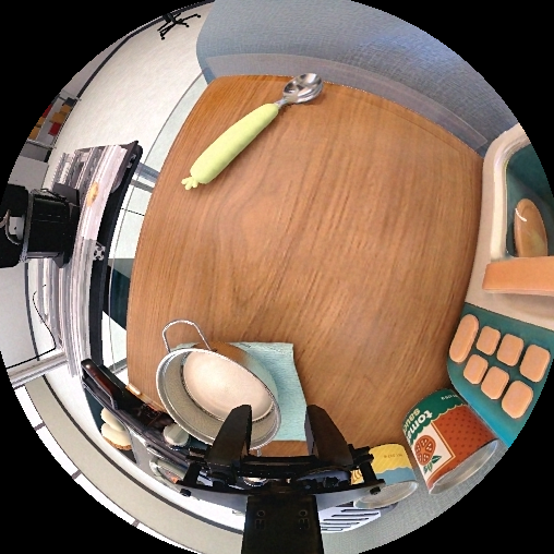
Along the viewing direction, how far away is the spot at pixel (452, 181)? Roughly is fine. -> 0.11 m.
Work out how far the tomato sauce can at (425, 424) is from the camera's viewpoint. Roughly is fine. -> 0.10 m.
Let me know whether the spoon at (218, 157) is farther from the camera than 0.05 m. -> Yes.
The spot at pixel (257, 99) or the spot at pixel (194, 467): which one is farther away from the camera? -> The spot at pixel (257, 99).
